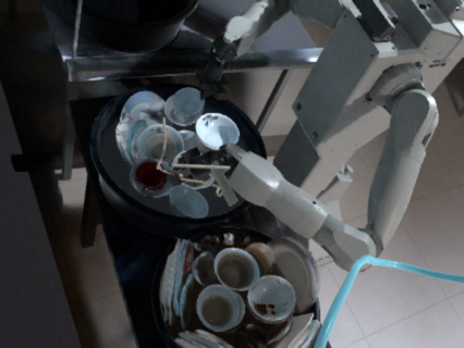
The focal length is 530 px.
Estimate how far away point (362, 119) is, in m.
1.682
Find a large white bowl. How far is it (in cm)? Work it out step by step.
Pixel: (211, 128)
Edges: (198, 135), (235, 124)
Apparent size = √((235 - 198)² + (135 - 124)²) = 39 px
Real size ≈ 13.9 cm
Depth = focal length × real size / apparent size = 530 × 13.9 / 39 = 188.9 cm
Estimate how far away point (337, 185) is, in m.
2.245
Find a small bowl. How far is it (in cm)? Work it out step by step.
Pixel: (187, 99)
Edges: (174, 109), (200, 94)
Apparent size = √((200 - 174)² + (109 - 94)²) = 30 px
Real size ≈ 10.5 cm
Depth = focal length × real size / apparent size = 530 × 10.5 / 30 = 185.5 cm
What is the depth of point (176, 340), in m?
1.442
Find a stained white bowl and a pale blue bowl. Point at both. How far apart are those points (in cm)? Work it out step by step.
Stained white bowl: at (269, 295), depth ≈ 168.3 cm
Pale blue bowl: at (185, 211), depth ≈ 171.8 cm
Difference across the image ≈ 37.7 cm
Depth difference = 171.8 - 168.3 = 3.5 cm
Total distance = √(difference across the image² + depth difference²) = √(37.7² + 3.5²) = 37.9 cm
